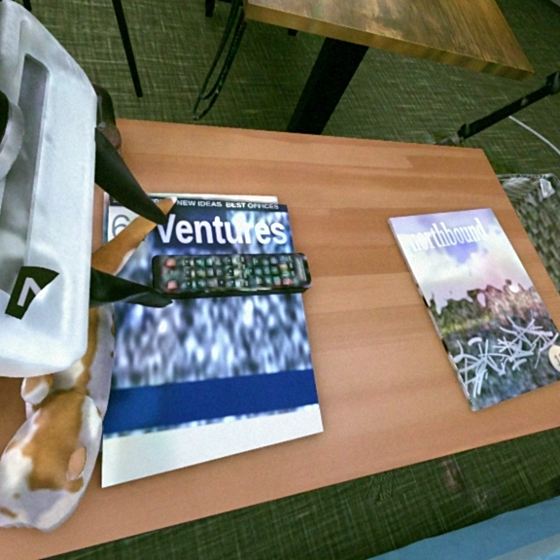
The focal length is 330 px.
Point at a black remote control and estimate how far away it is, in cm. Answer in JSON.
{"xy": [166, 274], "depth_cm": 32.1}
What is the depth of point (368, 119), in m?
1.30
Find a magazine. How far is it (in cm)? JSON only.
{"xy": [456, 274], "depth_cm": 44.8}
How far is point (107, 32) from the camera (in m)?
1.13
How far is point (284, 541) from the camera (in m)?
0.68
